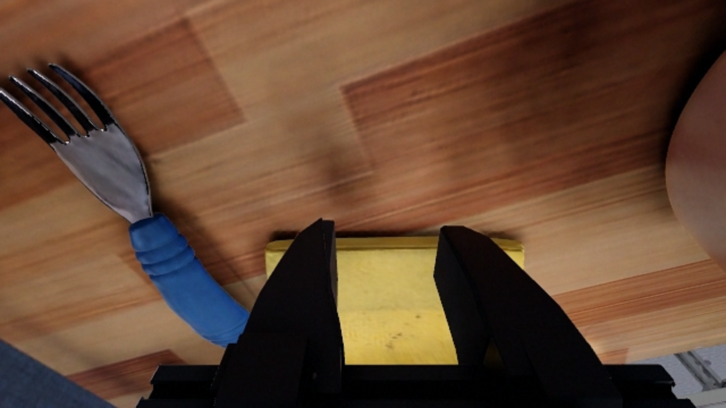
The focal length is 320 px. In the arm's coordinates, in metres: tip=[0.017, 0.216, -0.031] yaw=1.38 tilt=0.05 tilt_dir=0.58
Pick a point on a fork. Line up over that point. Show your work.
Fork: pixel (111, 149)
Where the gripper would land: (380, 210)
Offset right in the image ≈ -0.086 m
Offset up in the image ≈ 0.027 m
Image right, in the arm's axes = (cos(yaw), sin(yaw)) = (cos(1.38), sin(1.38)) = (0.190, 0.982)
Image up, in the arm's axes = (-sin(yaw), cos(yaw)) = (-0.982, 0.190)
Move = offset right * image right + offset up * image up = -0.086 * (0.190, 0.982) + 0.027 * (-0.982, 0.190) = (-0.043, -0.079) m
Target = tip + move = (0.017, 0.216) + (-0.043, -0.079) = (-0.026, 0.137) m
Length of the move = sqrt((-0.043)^2 + (-0.079)^2) = 0.090 m
Already lined up (within 0.02 m)? 0.090 >= 0.02, so no
